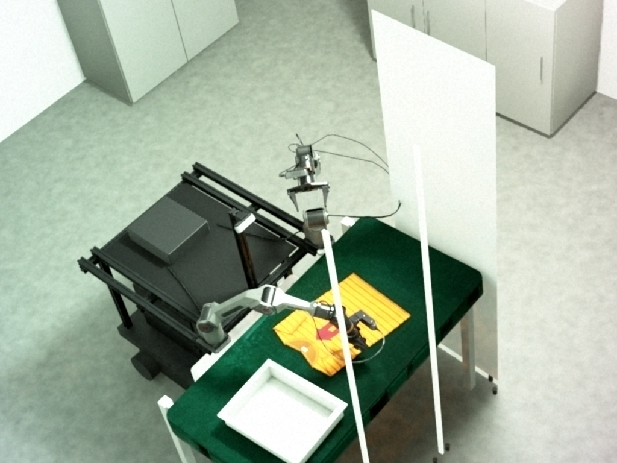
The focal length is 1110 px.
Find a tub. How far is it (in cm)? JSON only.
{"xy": [291, 410], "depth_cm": 402.1}
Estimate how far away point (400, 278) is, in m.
4.380
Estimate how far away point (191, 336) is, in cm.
427.0
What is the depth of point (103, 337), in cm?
533.9
